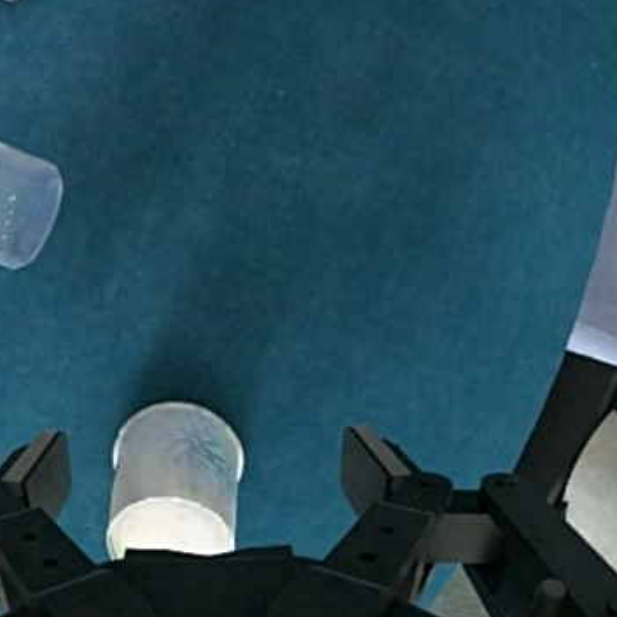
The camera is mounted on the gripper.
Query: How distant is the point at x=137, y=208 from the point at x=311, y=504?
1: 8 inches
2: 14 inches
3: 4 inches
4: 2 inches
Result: 1
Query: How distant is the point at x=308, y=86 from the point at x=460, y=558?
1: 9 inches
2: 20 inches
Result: 1
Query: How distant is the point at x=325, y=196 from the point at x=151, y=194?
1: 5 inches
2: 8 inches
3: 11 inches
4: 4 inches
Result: 4
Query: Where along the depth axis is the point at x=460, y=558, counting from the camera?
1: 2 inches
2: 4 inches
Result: 2
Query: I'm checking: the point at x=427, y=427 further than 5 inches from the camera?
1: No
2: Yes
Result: 2
